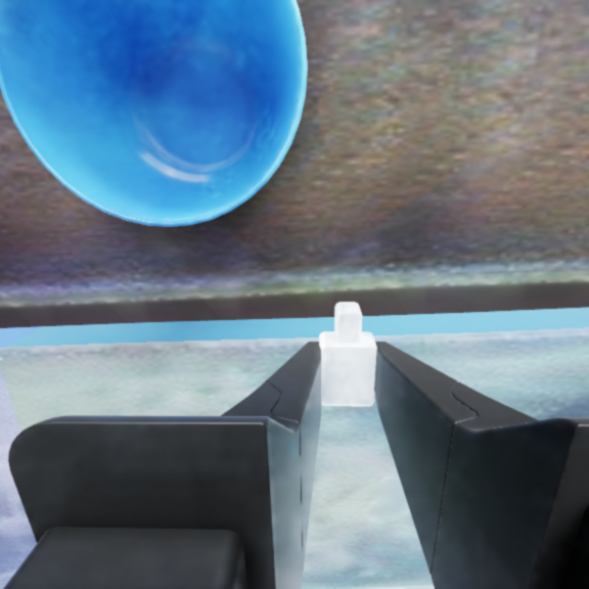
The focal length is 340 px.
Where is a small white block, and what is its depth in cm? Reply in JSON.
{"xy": [338, 368], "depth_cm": 10.2}
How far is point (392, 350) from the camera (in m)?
0.097
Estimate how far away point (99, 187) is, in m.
0.115
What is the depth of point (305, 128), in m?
0.148
